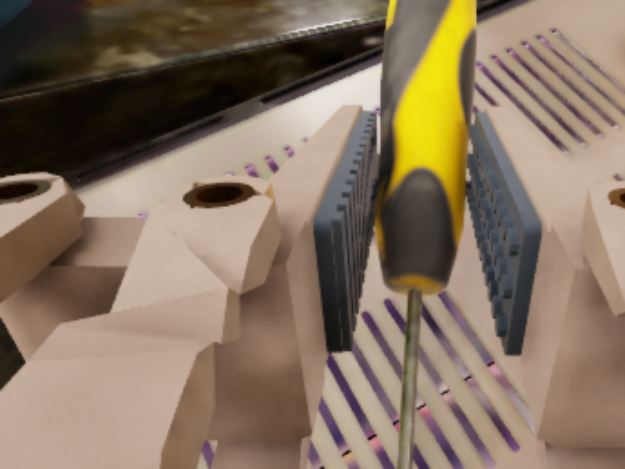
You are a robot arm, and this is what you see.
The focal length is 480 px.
Let me check the distance from the yellow black screwdriver located at (412, 162) to the surface at (410, 203). Answer in a sentence.
The actual distance between the yellow black screwdriver located at (412, 162) and the surface at (410, 203) is close to 9 mm.

Figure out the depth difference between the surface at (386, 0) and the closer surface at (410, 459)
Answer in a sentence.
How much farther the surface at (386, 0) is than the surface at (410, 459) from the camera: 245 mm.

Taking depth into account, what's the distance between the surface at (424, 241) and the surface at (274, 109)? Answer in a sentence.
A straight line from the surface at (424, 241) to the surface at (274, 109) would be 122 mm long.

Is the surface at (274, 109) less than 400 mm from the camera?
yes

From this vantage point, how far off is the yellow black screwdriver located at (412, 162)? Answer in a sentence.
The camera depth at the yellow black screwdriver located at (412, 162) is 96 mm.

